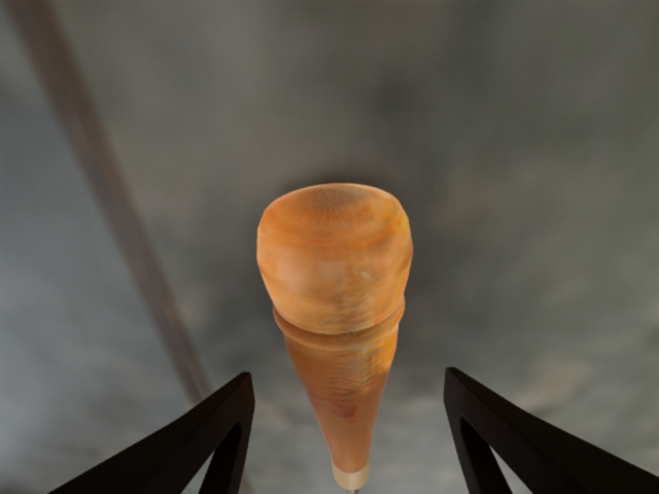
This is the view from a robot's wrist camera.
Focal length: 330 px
**Estimate how far point 506,448 lies from point 341,327 in the physical scene. Measure in meters. Leave out the unit.**
0.043

**Estimate how far point 132,452 lies from point 395,241 in the physical scene. Measure in meters. Leave out the unit.**
0.066

**Estimate how far point 311,265 lies from point 539,434 in the physical scene. Measure in meters. Leave out the unit.**
0.055

**How far from the camera would you say point 539,434 is in meters? Leave out the unit.**
0.064

**How far into the scene is point 341,327, counting from the camera in meters? Leave out the unit.**
0.071

